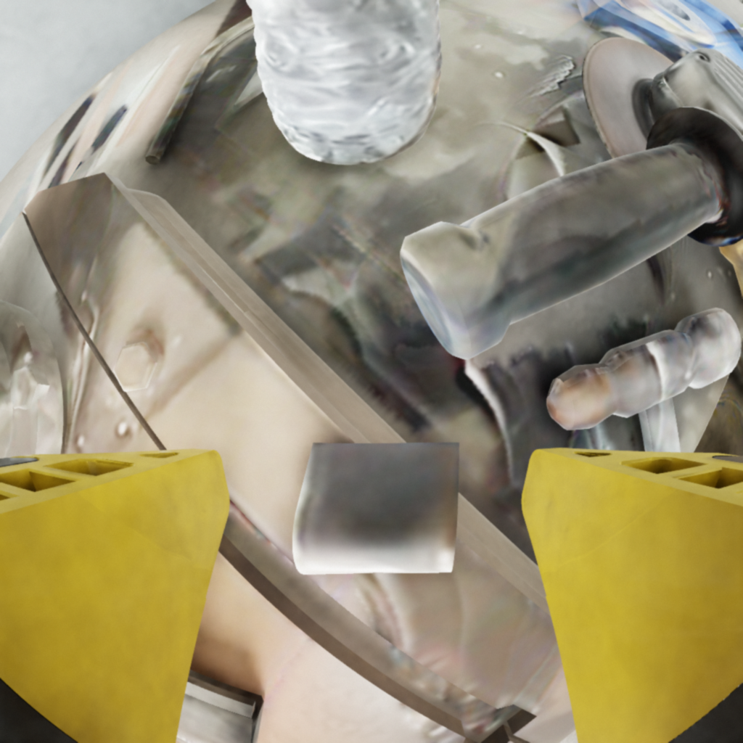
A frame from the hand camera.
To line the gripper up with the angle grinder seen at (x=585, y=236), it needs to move 4.5 cm right.
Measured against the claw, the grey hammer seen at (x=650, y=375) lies right.
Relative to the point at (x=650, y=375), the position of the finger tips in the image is lower.
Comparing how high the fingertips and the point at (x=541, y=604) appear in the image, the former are higher.
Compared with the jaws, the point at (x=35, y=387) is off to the left.
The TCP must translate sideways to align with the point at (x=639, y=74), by 13.8 cm right.
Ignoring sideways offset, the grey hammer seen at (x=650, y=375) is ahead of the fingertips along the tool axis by 3.6 cm.
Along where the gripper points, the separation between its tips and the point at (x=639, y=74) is 10.2 cm.
